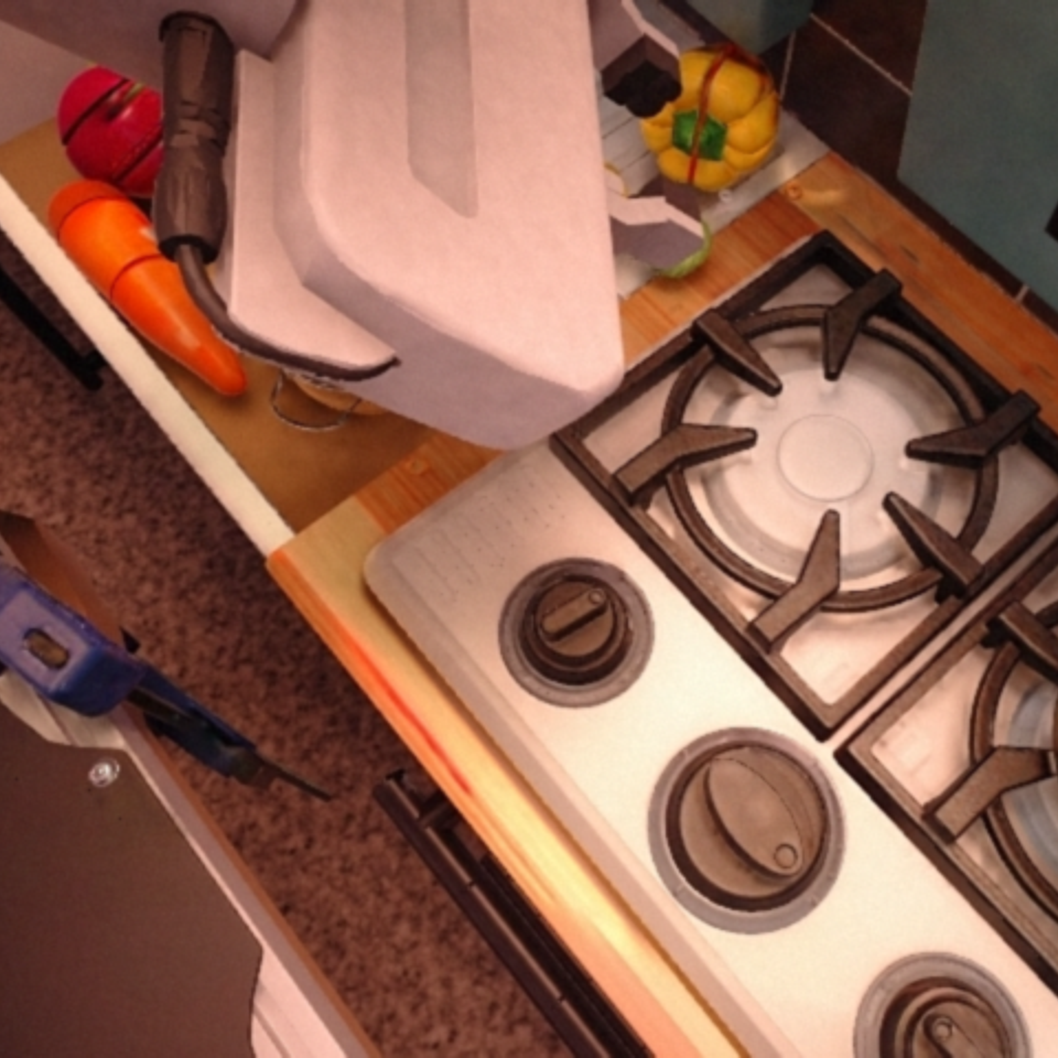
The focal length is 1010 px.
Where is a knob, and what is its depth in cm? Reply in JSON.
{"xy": [752, 796], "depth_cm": 28.7}
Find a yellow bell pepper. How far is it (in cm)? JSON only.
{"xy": [750, 122], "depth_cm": 37.4}
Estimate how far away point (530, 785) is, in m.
0.318
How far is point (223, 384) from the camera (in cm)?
44.2
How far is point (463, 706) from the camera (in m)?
0.327
